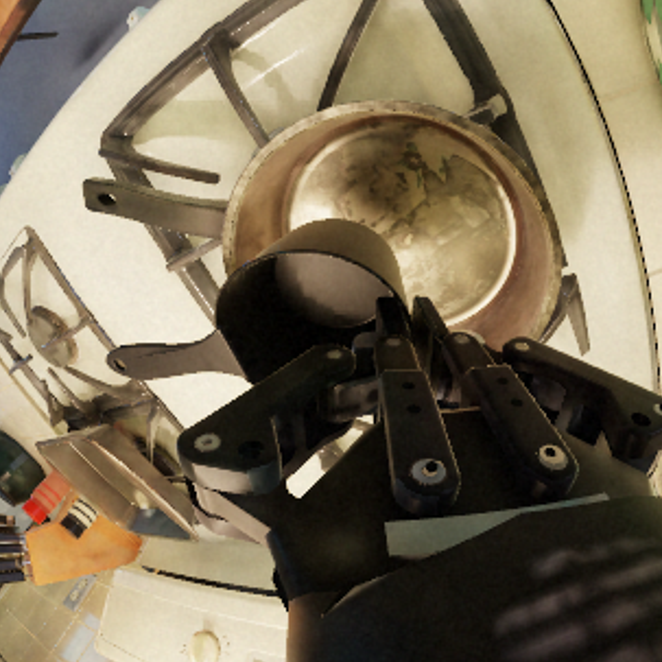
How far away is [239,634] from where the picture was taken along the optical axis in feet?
1.302

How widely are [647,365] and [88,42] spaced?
171.2 cm

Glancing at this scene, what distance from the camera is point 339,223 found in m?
0.168

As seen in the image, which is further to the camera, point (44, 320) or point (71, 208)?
point (44, 320)

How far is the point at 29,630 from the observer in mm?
674

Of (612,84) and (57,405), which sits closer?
(612,84)

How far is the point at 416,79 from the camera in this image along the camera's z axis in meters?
0.210

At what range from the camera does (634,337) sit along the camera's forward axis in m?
0.244

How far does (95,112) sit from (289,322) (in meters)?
0.227

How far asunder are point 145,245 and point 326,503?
29.7 cm

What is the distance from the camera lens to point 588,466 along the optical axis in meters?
0.077

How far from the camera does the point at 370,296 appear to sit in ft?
0.645

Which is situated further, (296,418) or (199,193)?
(199,193)

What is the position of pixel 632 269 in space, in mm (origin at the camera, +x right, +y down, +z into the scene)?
(192, -33, 220)

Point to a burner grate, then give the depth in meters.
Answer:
[455, 22], 0.173 meters

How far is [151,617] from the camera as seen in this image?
0.468 metres

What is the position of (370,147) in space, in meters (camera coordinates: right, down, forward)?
(0.021, -0.095, 0.205)
